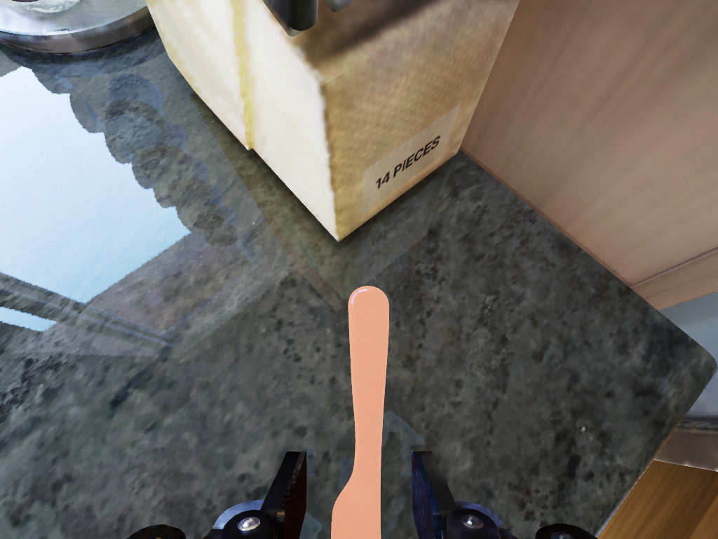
Operator: which one is more distant the surface at 437,9 or the orange knife at pixel 363,506
Robot: orange knife at pixel 363,506
Operator: Please report the distance between the lens and the surface at 341,217. [meters] Roughly is fine. Leave out the unit.
Robot: 0.18
Operator: Tell me the distance from the viewpoint to the surface at 428,505. [meters] Roughly is fine. Leave out the unit.
Robot: 0.10
Operator: I want to know how far the surface at 296,171 is from the camera. [meters] Roughly is fine. Leave out the unit.
Robot: 0.18
Operator: Which lies at a shorter distance from the camera: the surface at 330,128 or the surface at 235,514?
Robot: surface at 235,514
Operator: What's the camera's distance to the surface at 228,47 (meters)? Roughly is fine. Leave out the unit.
Robot: 0.14
